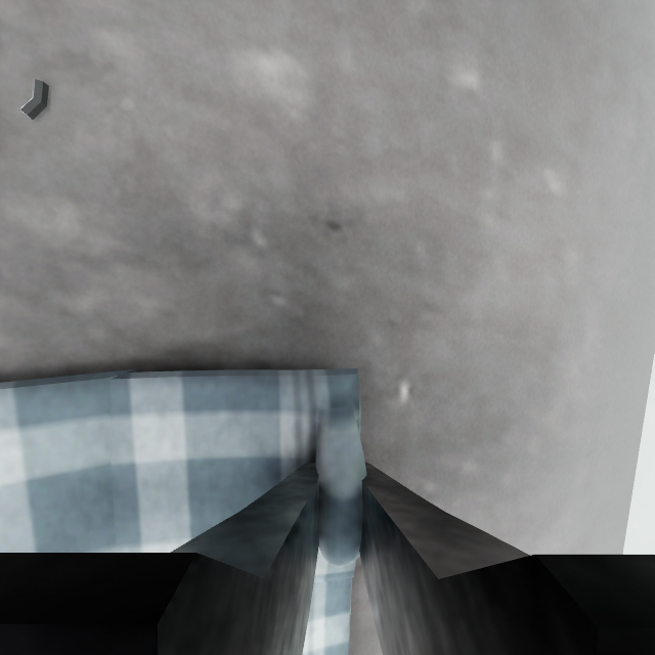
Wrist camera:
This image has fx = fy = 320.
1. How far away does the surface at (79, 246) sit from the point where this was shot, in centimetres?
That's 8.5 centimetres.
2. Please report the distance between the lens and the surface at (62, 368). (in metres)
About 0.087 metres from the camera.
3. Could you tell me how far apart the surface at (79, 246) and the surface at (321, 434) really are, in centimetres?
The distance is about 8.2 centimetres.
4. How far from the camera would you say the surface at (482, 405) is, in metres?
Approximately 0.162 metres.
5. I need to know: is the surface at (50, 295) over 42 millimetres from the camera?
yep
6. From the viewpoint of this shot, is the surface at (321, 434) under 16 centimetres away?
yep
